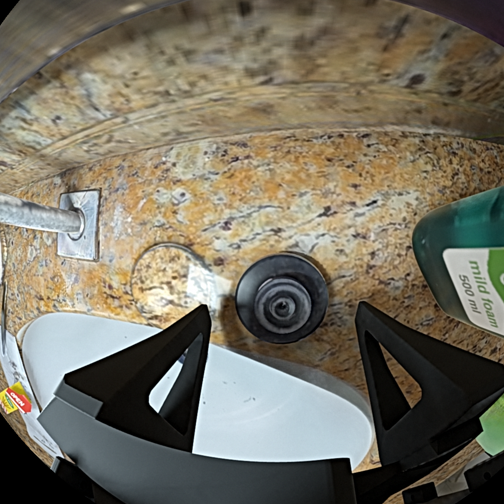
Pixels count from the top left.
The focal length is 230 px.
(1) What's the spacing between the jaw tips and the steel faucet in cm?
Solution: 14.2
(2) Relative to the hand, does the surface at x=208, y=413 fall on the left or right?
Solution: left
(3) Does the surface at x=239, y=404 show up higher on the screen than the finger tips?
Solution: no
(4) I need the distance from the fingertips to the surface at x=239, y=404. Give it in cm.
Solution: 24.3
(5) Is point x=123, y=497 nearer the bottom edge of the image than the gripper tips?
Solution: yes
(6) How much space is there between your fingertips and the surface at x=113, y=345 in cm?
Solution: 30.3
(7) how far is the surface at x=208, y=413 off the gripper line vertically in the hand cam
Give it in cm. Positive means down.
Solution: 25.1
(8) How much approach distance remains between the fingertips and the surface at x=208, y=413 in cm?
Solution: 3.7
